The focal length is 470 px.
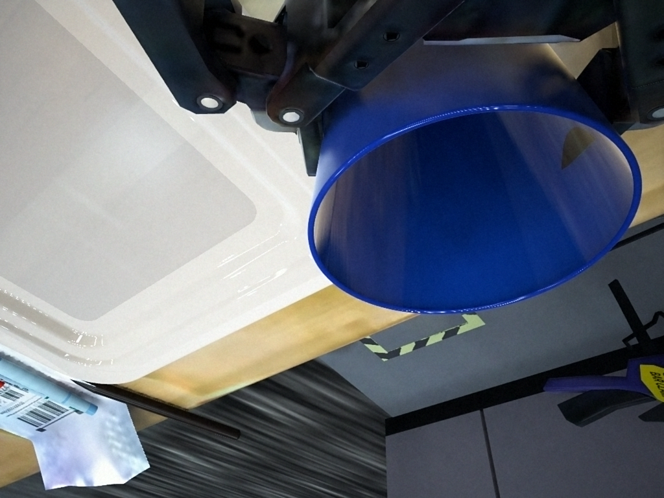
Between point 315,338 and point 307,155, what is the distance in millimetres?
208

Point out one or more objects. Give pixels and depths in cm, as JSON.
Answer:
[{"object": "light blue marker", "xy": [56, 394], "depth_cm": 37.0}, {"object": "black pen", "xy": [132, 401], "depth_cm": 38.2}]

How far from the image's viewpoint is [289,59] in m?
0.10

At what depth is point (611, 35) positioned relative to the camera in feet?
0.60

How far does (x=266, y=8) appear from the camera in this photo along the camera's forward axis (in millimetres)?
180

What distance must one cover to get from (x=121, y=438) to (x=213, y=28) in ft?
1.27

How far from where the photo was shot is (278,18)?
0.11 m

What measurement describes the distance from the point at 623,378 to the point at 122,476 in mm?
585

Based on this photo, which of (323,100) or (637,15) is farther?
(323,100)

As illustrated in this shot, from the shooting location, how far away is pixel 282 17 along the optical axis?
11.0cm

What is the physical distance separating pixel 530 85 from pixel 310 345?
0.873 ft

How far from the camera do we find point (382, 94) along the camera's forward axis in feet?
0.34

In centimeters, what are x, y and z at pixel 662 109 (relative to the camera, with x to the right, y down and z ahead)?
(7.6, -3.2, 10.8)

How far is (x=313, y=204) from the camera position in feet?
0.36

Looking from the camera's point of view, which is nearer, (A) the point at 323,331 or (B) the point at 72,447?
(A) the point at 323,331

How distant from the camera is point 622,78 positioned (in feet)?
0.38

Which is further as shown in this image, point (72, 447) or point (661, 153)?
point (72, 447)

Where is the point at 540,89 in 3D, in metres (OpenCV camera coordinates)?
(0.042, -0.032, 0.093)
